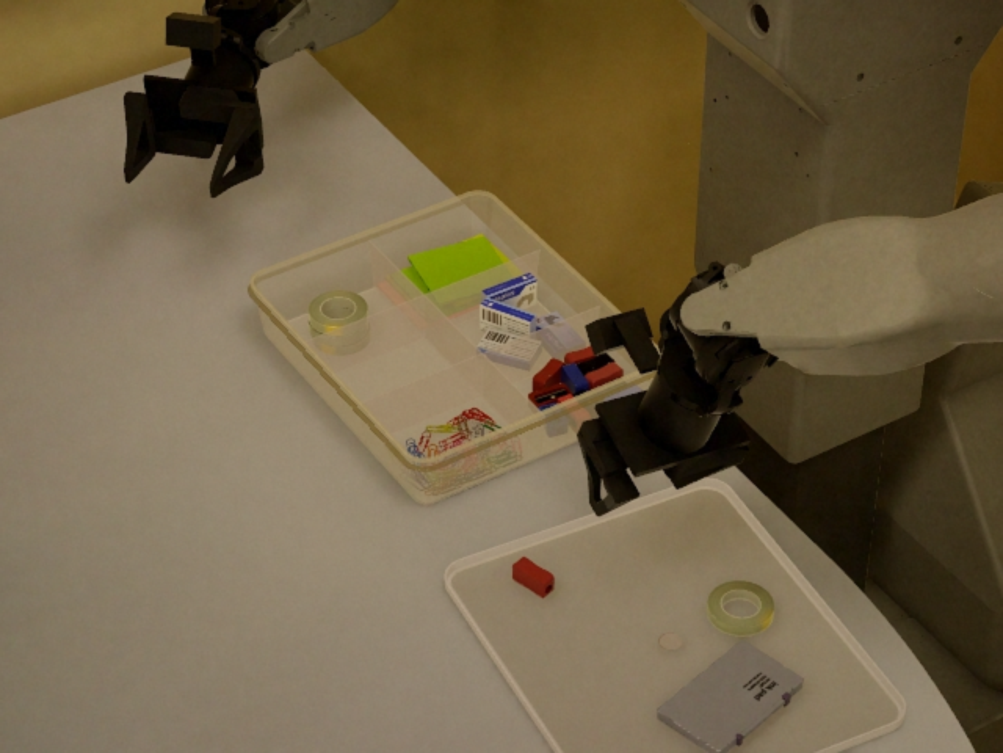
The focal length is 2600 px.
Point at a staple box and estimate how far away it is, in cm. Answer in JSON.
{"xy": [503, 320], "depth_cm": 227.1}
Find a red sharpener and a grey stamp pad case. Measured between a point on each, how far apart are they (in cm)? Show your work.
Red sharpener: at (532, 579), depth ≈ 203.2 cm
Grey stamp pad case: at (716, 727), depth ≈ 192.0 cm
Gap across the image ≈ 16.8 cm
Depth gap = 203.2 - 192.0 = 11.2 cm
Total distance = √(gap across the image² + depth gap²) = √(16.8² + 11.2²) = 20.2 cm
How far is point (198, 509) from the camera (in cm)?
212.0
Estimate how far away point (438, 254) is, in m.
2.35
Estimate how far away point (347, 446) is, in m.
2.18
